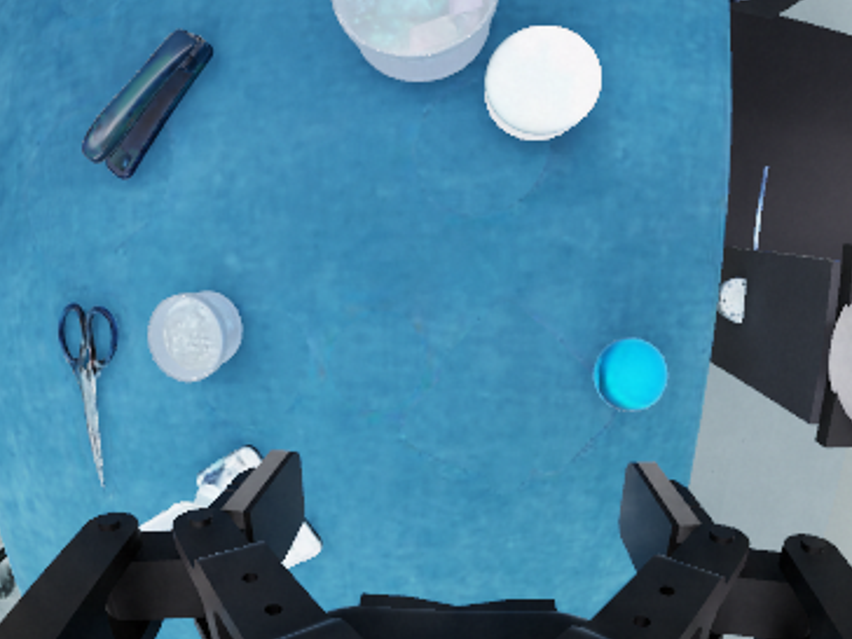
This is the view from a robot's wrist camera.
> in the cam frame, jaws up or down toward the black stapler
up
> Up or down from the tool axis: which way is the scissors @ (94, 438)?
down
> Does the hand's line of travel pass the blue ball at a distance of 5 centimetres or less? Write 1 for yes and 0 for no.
0
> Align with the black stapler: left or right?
left
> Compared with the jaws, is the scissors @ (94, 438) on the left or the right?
left
